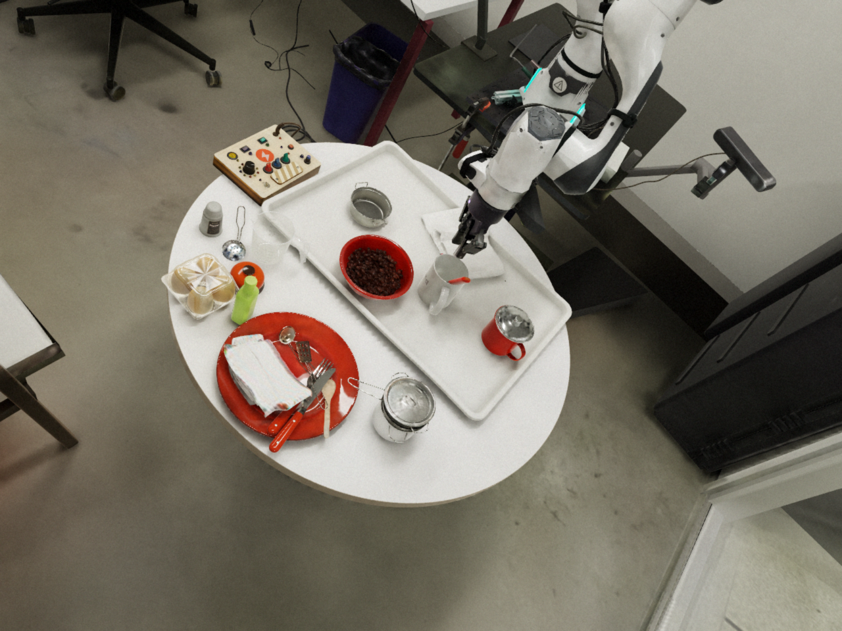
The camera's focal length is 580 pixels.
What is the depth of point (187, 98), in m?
2.35
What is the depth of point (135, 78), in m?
2.30
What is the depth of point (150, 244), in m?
1.94
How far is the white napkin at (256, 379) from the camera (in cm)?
105.1
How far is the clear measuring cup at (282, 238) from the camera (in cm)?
112.7
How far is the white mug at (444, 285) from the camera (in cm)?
127.0
